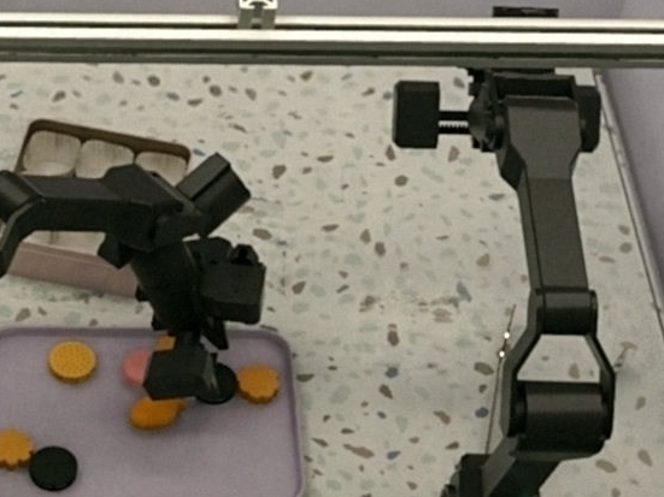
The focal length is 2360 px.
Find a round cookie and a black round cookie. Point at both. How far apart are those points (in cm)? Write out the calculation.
Round cookie: pixel (62, 364), depth ≈ 231.5 cm
Black round cookie: pixel (46, 466), depth ≈ 222.5 cm
Offset in the image plane ≈ 8.9 cm
Depth offset = 231.5 − 222.5 = 9.0 cm
Straight-line distance = √(offset in the image plane² + depth offset²) = √(8.9² + 9.0²) = 12.7 cm
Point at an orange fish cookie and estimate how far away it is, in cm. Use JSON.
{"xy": [144, 418], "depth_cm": 227.2}
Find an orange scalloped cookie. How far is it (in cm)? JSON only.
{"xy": [10, 453], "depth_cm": 223.2}
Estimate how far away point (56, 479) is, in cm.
221.5
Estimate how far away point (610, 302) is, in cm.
243.7
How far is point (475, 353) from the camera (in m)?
2.377
